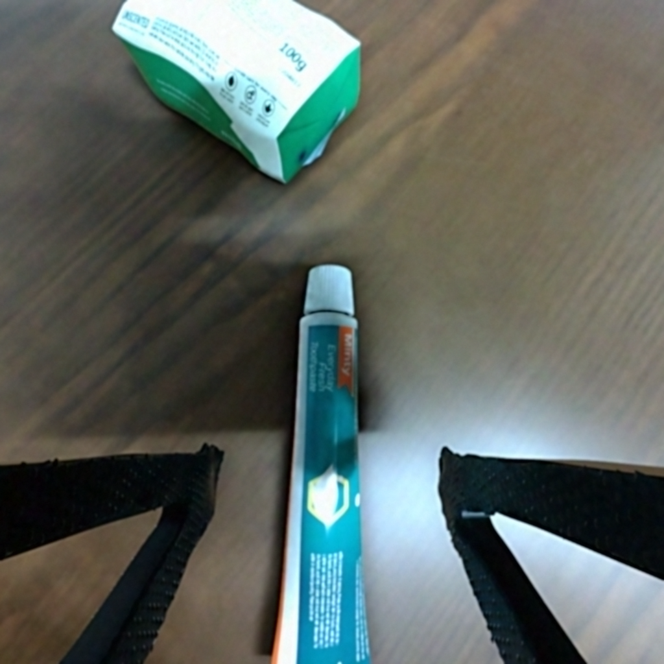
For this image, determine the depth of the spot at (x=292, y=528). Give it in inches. 3.2 inches
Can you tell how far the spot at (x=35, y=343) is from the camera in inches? 4.1 inches
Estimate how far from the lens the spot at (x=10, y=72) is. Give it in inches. 4.9 inches
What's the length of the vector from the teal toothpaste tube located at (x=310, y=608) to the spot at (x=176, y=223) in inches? 6.0 inches
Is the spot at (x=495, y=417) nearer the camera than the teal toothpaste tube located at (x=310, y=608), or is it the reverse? the teal toothpaste tube located at (x=310, y=608)
